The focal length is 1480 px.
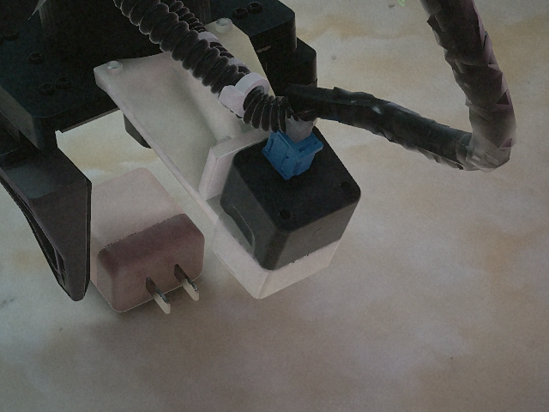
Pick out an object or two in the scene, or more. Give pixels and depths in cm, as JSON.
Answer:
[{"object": "pink plug", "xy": [161, 245], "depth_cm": 56.1}]

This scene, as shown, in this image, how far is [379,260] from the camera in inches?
23.66

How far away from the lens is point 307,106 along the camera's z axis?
1.391 ft

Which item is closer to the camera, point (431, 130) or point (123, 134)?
point (431, 130)

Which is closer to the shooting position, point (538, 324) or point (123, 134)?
point (538, 324)

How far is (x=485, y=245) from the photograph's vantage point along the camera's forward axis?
611 mm

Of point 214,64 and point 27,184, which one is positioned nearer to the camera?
point 214,64

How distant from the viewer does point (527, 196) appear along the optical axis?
633mm

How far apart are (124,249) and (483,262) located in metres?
0.149

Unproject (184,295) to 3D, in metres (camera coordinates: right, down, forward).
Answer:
(-0.035, 0.035, 0.581)

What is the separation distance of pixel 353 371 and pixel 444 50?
0.267 metres

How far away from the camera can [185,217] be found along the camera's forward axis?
573mm

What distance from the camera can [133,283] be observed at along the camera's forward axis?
561mm

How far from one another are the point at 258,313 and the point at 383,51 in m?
0.172

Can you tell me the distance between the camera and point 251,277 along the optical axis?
18.15 inches

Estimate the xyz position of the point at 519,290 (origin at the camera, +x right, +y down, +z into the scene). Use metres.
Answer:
(0.098, 0.034, 0.595)

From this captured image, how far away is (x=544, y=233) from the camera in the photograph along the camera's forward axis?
619mm

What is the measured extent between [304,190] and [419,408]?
14.5 cm
